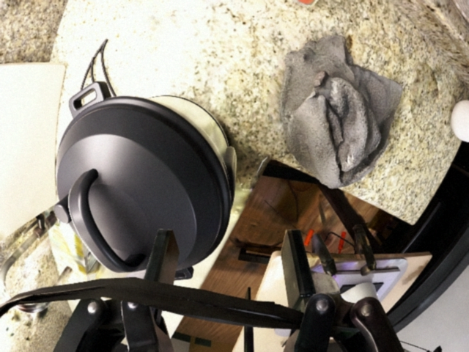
end effector tip to the gray towel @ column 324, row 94 distance: 13 inches
forward gap from the fingertips along the gripper's pointing direction to pixel column 98, row 105: 6 inches
measured depth of pixel column 184, row 15: 13 inches
lateral move to align with pixel column 98, row 105: left: 6 inches
pixel column 184, row 15 horizontal offset from tool tip: left: 4 inches
pixel column 286, row 56 left/right of gripper: right
